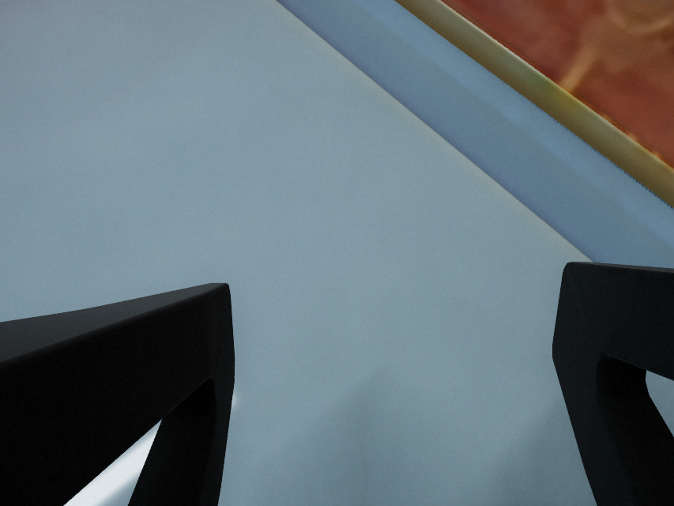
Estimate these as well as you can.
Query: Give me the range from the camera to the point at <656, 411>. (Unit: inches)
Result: Its depth is about 3 in.
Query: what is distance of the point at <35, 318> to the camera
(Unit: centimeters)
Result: I'd estimate 5 cm.
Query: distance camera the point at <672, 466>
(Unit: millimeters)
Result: About 70 mm.
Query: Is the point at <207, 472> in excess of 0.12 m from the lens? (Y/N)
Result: N
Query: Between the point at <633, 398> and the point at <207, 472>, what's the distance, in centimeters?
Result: roughly 5 cm
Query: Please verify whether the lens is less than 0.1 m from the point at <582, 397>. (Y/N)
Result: Y
